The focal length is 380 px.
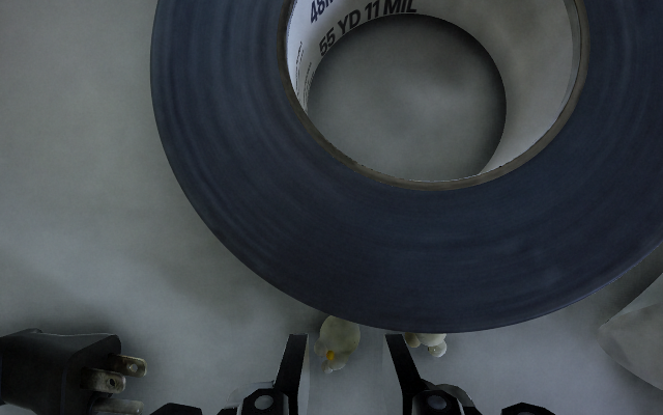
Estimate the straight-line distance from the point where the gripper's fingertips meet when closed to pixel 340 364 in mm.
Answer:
4

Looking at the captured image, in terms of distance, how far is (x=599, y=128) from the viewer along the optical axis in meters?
0.10

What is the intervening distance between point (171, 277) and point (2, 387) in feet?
0.21

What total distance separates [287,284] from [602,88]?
9.4cm

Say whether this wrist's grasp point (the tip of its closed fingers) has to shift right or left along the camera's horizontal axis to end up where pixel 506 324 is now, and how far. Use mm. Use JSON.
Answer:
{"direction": "right", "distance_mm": 38}

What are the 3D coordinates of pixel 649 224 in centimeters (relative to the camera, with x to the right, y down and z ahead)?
(7.7, 0.4, 9.4)

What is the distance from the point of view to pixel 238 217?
99 mm

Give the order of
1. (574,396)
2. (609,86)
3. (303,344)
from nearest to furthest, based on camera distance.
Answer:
(609,86), (303,344), (574,396)

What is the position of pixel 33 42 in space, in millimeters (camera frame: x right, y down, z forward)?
(-127, -70, 164)

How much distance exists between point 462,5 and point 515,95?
0.126 ft

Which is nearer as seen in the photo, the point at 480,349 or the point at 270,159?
the point at 270,159

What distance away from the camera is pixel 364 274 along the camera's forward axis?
0.10m

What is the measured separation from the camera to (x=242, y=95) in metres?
0.10

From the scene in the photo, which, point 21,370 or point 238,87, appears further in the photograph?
point 21,370

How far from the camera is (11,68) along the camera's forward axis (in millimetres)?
164

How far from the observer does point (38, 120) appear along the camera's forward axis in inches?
6.37

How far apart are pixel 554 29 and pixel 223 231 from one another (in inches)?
4.30

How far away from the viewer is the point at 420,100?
156mm

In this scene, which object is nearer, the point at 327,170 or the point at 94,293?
the point at 327,170

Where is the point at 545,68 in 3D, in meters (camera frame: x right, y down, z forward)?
(0.065, -0.042, 0.118)

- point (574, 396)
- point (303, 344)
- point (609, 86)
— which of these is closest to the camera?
point (609, 86)

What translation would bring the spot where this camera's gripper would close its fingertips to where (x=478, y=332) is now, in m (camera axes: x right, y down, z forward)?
(0.053, -0.005, 0.013)

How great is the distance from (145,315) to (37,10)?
0.452ft

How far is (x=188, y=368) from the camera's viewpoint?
15.3 centimetres

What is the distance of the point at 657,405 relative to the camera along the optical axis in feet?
0.48

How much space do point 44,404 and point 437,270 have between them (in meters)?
0.14

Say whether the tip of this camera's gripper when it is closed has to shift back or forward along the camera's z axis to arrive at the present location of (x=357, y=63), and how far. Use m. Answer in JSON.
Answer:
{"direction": "forward", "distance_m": 0.022}
